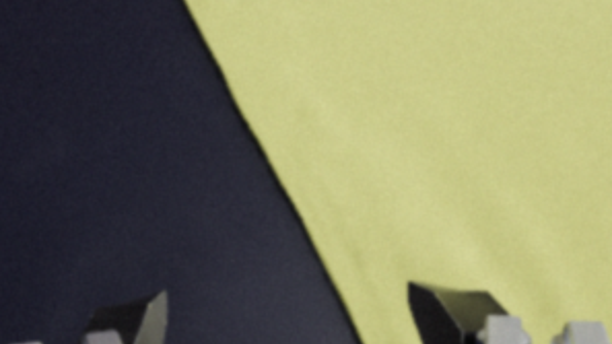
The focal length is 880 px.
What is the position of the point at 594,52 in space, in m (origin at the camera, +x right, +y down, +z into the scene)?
(0.123, -0.051, 0.384)

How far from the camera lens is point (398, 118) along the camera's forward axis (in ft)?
1.145

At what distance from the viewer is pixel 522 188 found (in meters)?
0.330

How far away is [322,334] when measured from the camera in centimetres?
28.6

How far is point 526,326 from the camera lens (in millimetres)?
291

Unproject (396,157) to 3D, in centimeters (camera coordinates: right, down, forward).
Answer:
(3.4, -0.6, 33.5)

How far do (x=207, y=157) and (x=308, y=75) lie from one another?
0.196ft

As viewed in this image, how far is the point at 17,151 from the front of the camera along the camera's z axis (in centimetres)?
32.4

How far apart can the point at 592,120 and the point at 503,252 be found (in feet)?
0.266

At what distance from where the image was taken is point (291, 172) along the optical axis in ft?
1.066

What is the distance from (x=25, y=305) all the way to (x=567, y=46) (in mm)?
248

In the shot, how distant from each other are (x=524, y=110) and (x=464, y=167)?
0.141ft

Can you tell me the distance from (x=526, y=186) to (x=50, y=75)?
7.55 inches

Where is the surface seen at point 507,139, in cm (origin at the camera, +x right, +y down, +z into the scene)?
(7.8, -1.3, 34.7)

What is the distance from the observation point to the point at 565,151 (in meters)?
0.345

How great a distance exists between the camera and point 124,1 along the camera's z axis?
1.272 feet

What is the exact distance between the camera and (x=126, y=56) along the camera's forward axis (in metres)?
0.364
